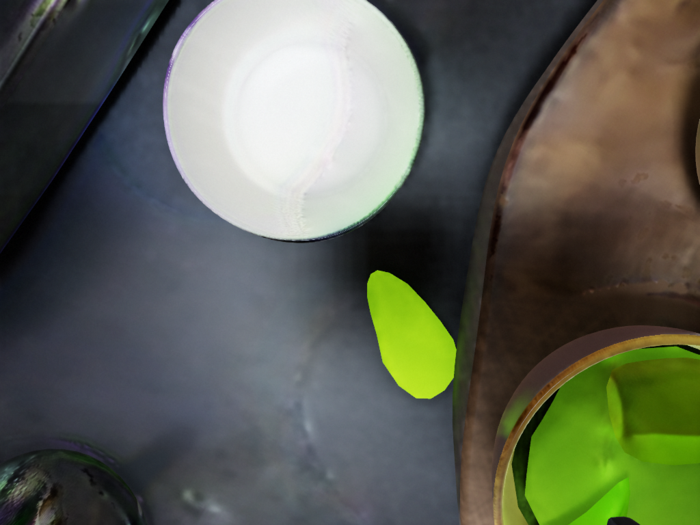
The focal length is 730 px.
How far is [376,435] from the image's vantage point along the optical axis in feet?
1.265

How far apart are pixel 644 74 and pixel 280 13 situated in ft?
0.519

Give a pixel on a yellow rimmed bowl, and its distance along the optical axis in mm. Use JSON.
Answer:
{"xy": [593, 345], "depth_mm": 244}

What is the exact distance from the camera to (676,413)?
0.798 ft

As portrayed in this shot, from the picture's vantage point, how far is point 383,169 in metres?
0.346

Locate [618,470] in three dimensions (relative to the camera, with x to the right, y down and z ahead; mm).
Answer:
(93, 72, 253)

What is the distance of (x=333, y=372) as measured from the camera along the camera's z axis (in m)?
0.382

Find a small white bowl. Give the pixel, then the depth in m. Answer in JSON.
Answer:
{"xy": [253, 126], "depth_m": 0.361}

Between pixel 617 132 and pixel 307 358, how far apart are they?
0.191 m

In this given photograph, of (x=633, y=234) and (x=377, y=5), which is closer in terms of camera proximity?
(x=633, y=234)

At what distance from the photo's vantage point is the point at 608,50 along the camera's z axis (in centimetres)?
27.4

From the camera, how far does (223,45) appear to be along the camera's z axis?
331 mm

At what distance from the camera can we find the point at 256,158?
0.364 meters

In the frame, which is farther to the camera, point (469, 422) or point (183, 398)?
point (183, 398)

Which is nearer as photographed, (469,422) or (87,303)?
(469,422)

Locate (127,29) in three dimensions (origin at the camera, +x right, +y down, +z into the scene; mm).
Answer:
(-98, -102, 321)

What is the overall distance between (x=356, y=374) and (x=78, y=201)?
0.171 meters

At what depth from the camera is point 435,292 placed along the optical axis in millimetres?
371

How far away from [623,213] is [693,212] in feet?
0.086

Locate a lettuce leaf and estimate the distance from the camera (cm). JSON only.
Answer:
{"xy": [418, 329], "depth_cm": 37.0}
